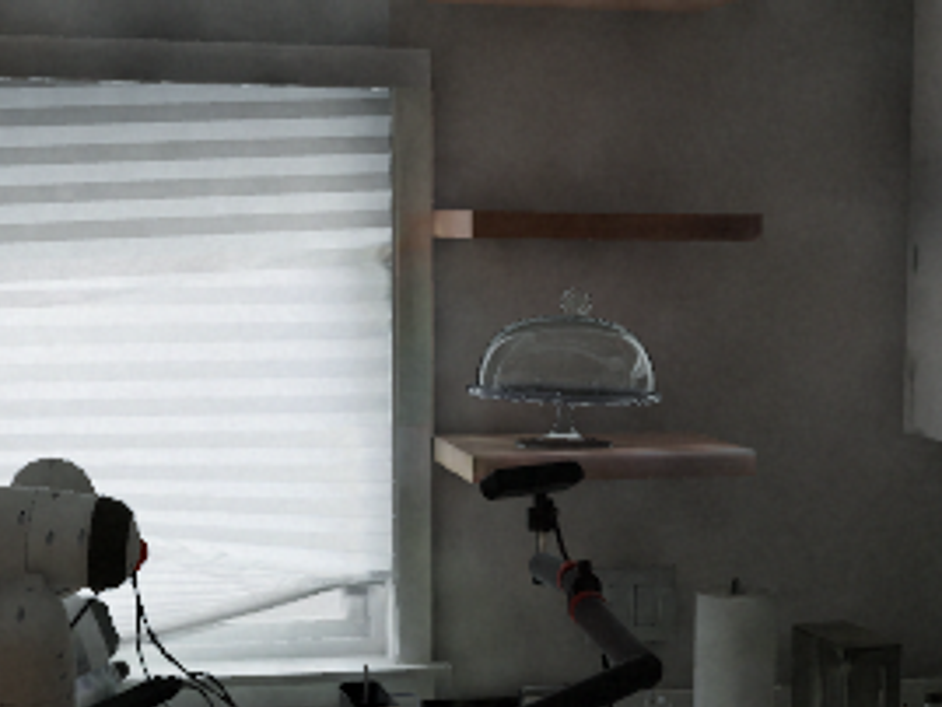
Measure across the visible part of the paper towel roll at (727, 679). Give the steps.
Actual size ≈ 12.6 cm
Edge pixels: (693, 679), (773, 679)
Apparent size = 773 − 693 = 80 px
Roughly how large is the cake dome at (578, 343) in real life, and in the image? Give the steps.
Actual size ≈ 22.9 cm
Edge pixels: (487, 343), (643, 343)
Apparent size = 643 − 487 = 156 px
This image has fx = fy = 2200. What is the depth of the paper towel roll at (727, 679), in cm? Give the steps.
Depth = focal length × actual size ÷ apparent size = 2200 × 12.6 ÷ 80 = 346.5 cm
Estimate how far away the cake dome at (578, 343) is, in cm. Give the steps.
Depth = focal length × actual size ÷ apparent size = 2200 × 22.9 ÷ 156 = 322.9 cm
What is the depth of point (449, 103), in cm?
337.2
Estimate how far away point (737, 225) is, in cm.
319.2
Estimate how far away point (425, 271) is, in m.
3.38
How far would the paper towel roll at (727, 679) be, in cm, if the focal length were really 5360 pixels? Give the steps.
Depth = focal length × actual size ÷ apparent size = 5360 × 12.6 ÷ 80 = 844.2 cm
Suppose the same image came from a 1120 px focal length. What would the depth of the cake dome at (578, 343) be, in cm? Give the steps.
Depth = focal length × actual size ÷ apparent size = 1120 × 22.9 ÷ 156 = 164.4 cm
